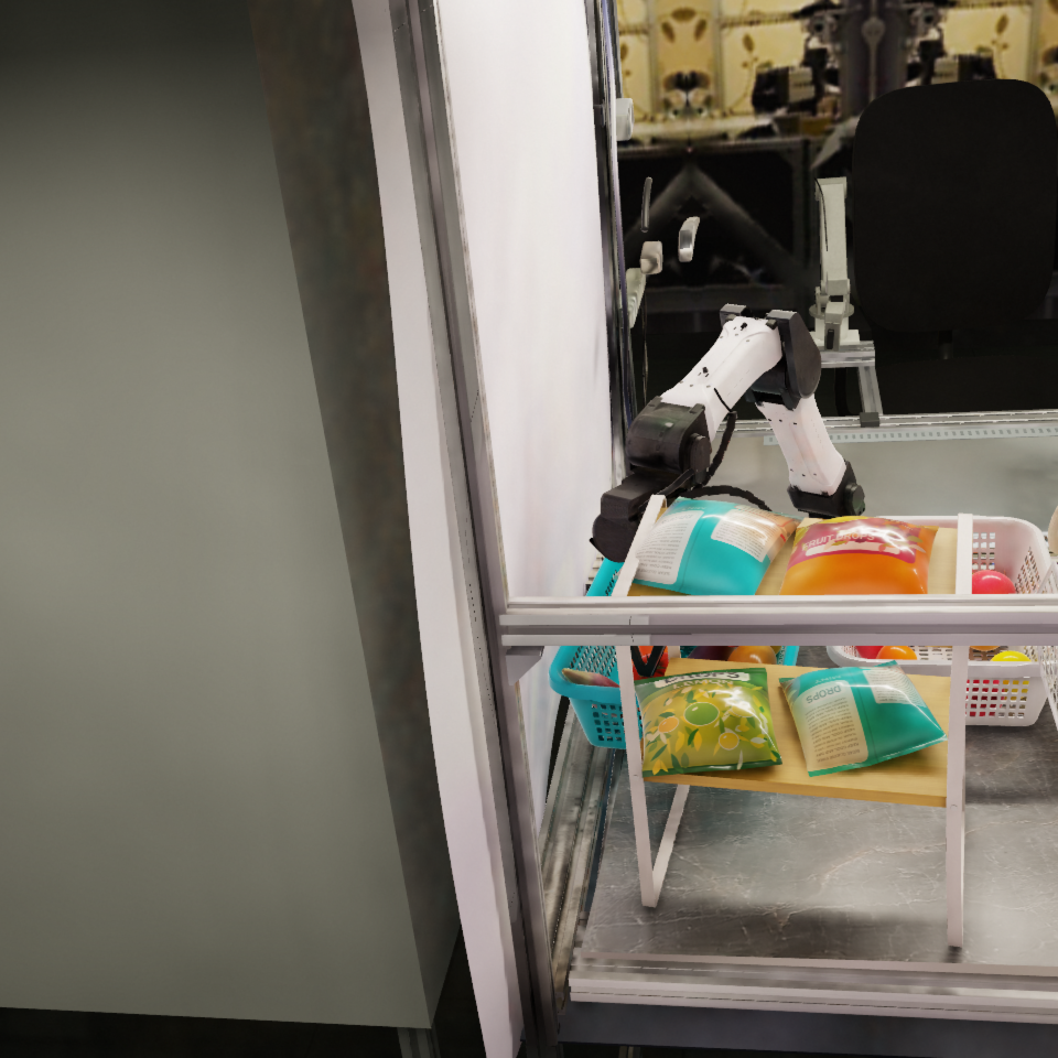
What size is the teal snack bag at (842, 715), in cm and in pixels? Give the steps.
Physical size ~ 12.0 cm
Opposite edges: (796, 730), (918, 692)
Size in the image = sqrt((918 - 796)**2 + (730 - 692)**2) = 128 px
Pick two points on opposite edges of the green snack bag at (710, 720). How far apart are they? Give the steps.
Physical size ~ 12.1 cm
Opposite edges: (642, 727), (771, 715)
Size in the image = sqrt((771 - 642)**2 + (727 - 715)**2) = 130 px
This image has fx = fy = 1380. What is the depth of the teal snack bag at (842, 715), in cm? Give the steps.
Depth = focal length * physical size / size in the image = 1380 * 12.0 / 128 = 129.4 cm
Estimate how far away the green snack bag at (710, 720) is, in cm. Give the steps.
Depth = focal length * physical size / size in the image = 1380 * 12.1 / 130 = 128.4 cm
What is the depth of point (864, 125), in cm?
313.4
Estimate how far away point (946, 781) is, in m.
1.22
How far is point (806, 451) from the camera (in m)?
1.74
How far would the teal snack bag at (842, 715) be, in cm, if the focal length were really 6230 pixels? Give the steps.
Depth = focal length * physical size / size in the image = 6230 * 12.0 / 128 = 584.1 cm
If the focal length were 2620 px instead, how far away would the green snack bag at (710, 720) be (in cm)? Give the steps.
Depth = focal length * physical size / size in the image = 2620 * 12.1 / 130 = 243.9 cm
